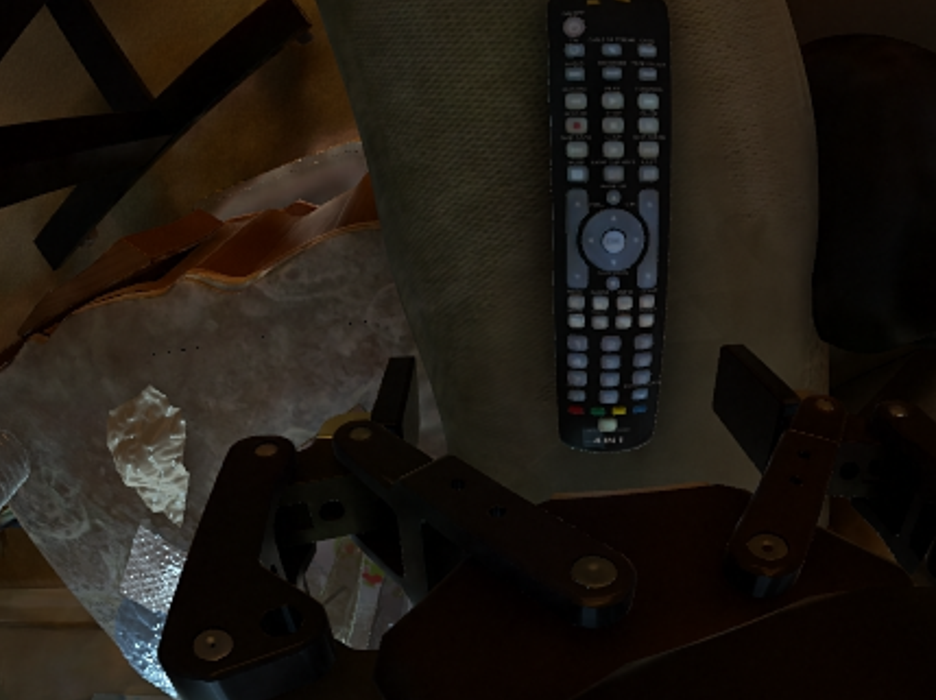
Operator: How far is the black remote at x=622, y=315 from my fingertips?
A) 74mm B) 31mm C) 48mm D) 114mm
Robot: A
Operator: Up or down in my own frame, to aim at the spot at x=910, y=164?
A) up B) down
Robot: A
Operator: For the gripper to line up with the spot at x=694, y=225, what vertical move in the gripper frame is needed?
A) 25mm up B) 25mm down
Robot: A
Operator: Which way should you move, and how far in each direction, so you point directly at the spot at x=694, y=90?
A) 74mm to the left, then 87mm down B) 74mm to the right, then 87mm up C) 74mm to the left, then 87mm up D) 74mm to the right, then 87mm down
Robot: B
Operator: Relative to my gripper, is the spot at x=694, y=225 on the left or the right?
A) right B) left
Robot: A
Operator: How far is the spot at x=694, y=90 in front of your fingers, counting only the gripper's forward direction?
A) 159mm B) 58mm C) 96mm D) 35mm
Robot: C
Operator: How much left-right adjustment before the fingers are lined up with the spot at x=910, y=164?
A) 193mm to the left B) 193mm to the right
Robot: B
Operator: Would a 120mm advance of the TCP along its approach vector fall short of the spot at x=910, y=164?
A) Yes B) No
Robot: B
